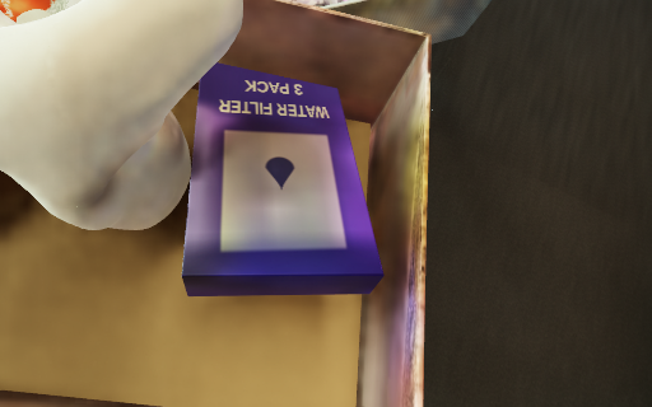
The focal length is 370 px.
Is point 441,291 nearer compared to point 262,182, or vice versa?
point 262,182

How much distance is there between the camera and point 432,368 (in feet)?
4.031

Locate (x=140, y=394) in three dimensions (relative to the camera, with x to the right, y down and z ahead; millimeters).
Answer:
(-178, 184, 354)

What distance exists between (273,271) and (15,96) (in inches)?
6.45

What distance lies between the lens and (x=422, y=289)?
10.80 inches

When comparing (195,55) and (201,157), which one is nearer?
(195,55)

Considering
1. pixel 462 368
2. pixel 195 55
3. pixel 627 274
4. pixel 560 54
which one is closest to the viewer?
pixel 195 55

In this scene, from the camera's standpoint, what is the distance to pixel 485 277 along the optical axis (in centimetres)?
134.9

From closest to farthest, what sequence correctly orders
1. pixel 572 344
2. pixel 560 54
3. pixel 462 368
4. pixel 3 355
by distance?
pixel 3 355 < pixel 462 368 < pixel 572 344 < pixel 560 54

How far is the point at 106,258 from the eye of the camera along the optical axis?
384 mm

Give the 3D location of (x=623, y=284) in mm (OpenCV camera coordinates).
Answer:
(1153, 314, 1426)

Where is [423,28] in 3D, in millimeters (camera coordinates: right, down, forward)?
(162, -292, 612)

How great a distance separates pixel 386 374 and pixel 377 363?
0.092 ft

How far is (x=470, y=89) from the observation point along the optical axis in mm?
1587

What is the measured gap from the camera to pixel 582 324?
4.438 feet

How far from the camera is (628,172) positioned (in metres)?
1.586

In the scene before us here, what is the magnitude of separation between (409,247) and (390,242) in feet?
0.170

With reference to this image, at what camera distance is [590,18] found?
182.5 cm

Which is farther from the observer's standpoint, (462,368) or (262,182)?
(462,368)

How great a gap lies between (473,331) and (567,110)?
3.564 feet

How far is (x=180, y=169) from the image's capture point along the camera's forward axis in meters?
0.336

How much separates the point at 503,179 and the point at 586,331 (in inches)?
24.67

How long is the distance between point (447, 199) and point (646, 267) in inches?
33.50
